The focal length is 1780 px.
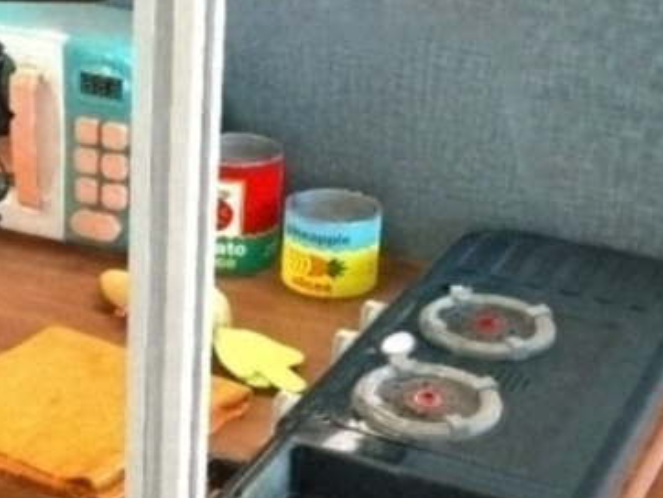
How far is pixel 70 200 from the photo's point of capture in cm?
125.8

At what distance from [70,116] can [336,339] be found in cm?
27.0

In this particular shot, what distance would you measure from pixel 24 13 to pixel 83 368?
1.008ft

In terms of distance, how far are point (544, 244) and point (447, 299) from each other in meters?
0.14

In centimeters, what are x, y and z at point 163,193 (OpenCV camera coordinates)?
(-5.0, -1.7, 52.9)

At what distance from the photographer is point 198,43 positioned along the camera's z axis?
1.652ft

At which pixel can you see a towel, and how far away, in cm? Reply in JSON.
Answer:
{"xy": [13, 416], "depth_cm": 103.2}

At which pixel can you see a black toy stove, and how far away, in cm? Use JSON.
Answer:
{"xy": [515, 434], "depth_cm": 98.3}

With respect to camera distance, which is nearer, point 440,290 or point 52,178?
point 440,290

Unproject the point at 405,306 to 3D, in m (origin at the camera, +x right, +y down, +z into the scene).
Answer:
(0.047, 0.036, 1.123)

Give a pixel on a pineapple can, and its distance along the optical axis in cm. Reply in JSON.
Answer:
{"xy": [334, 222], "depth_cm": 121.0}

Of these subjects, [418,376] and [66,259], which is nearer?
[418,376]

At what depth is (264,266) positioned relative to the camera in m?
1.26

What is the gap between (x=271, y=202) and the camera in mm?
1249

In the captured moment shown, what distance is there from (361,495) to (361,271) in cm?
31.1

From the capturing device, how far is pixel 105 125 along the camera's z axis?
121.9 centimetres

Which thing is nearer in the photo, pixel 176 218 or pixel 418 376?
pixel 176 218

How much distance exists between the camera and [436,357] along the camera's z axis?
1.06 m

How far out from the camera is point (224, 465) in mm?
943

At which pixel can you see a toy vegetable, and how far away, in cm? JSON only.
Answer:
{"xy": [235, 348], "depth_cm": 111.2}

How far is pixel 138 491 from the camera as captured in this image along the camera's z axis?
0.56 metres
